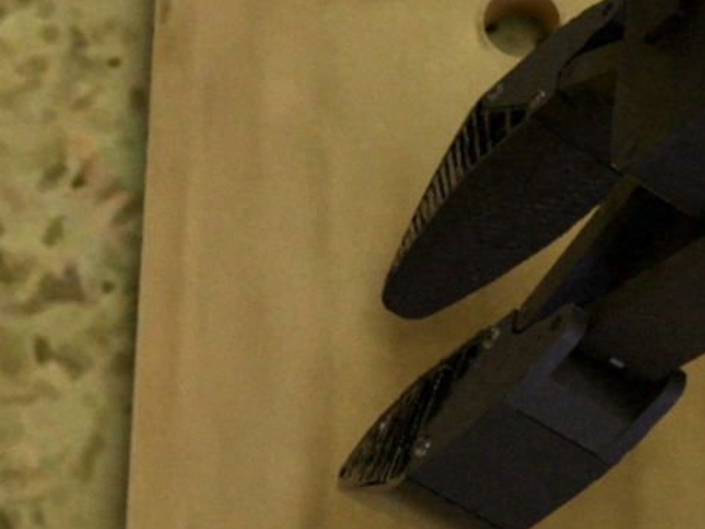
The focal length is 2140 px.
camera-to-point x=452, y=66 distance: 53.6 centimeters
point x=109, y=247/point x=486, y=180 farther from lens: Point x=109, y=247
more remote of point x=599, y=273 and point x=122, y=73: Point x=122, y=73
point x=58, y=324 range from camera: 53.4 centimeters
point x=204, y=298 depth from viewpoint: 51.8 centimeters
